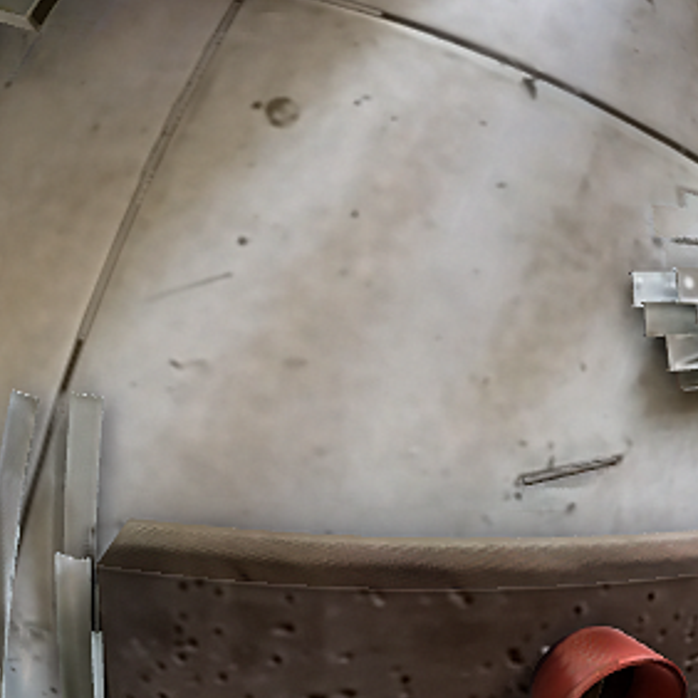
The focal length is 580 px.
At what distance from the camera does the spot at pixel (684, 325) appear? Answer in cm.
roughly 17 centimeters

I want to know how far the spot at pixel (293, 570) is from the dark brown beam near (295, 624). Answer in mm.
roughly 15 millimeters

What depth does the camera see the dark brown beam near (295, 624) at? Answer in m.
roughly 0.14 meters

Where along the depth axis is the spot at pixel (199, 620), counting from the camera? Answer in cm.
roughly 14 centimeters

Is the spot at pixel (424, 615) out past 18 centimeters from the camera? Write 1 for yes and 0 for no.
0

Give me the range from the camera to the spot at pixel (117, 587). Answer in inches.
roughly 6 inches

